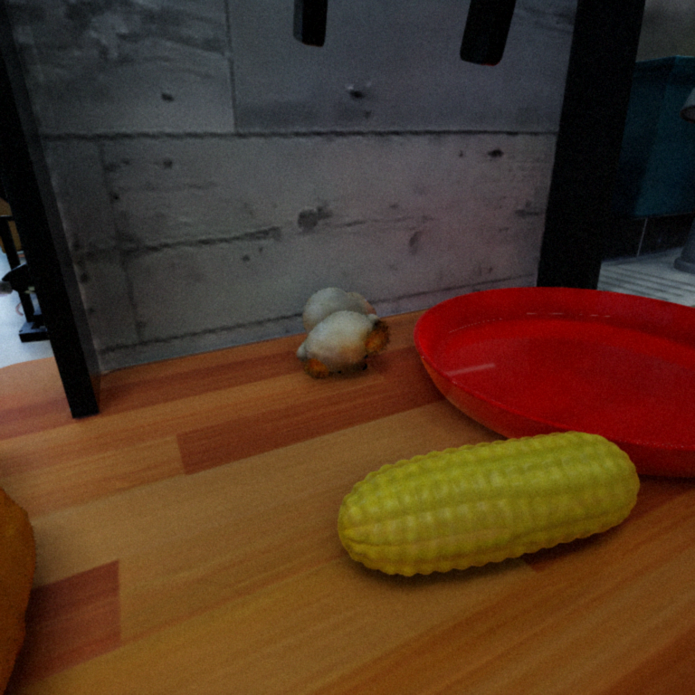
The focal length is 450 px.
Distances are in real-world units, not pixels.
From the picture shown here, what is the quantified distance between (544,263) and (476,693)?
328 millimetres

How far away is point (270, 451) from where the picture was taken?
18.5 cm

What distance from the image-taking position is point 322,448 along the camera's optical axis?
18.6 cm

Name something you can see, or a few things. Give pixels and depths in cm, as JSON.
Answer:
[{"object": "yellow corn", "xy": [417, 520], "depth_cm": 11.6}, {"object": "white plush animal", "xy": [343, 336], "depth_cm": 22.4}]

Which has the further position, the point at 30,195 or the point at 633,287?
the point at 633,287

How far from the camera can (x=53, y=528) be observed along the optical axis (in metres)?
0.149

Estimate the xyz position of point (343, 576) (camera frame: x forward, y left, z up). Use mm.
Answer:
(131, 1, -66)

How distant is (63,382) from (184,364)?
0.066 m

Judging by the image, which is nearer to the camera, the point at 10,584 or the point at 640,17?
the point at 10,584

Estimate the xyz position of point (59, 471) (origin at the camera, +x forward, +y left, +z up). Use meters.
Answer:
(0.176, 0.111, -0.048)

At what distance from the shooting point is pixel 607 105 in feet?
0.972

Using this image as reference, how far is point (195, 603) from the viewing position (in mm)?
124

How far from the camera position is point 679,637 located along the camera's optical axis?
0.113 metres

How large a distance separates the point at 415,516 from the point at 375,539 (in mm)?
12

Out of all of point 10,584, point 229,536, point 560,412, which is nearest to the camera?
point 10,584

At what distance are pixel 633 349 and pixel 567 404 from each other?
0.084m

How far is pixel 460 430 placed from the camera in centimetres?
19.6

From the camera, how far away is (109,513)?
6.10 inches
